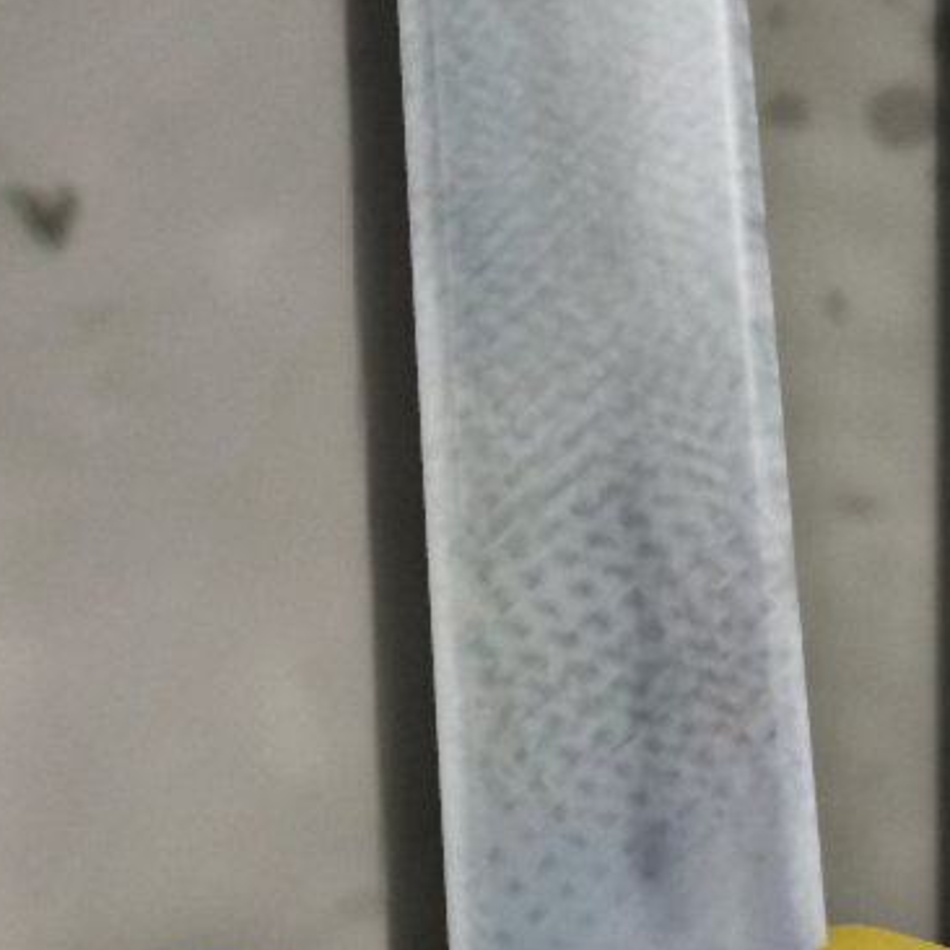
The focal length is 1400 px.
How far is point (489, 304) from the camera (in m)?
0.091
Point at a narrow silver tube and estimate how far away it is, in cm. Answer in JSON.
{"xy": [650, 792], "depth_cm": 8.7}
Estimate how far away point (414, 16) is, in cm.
9.3
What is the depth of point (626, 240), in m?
0.091
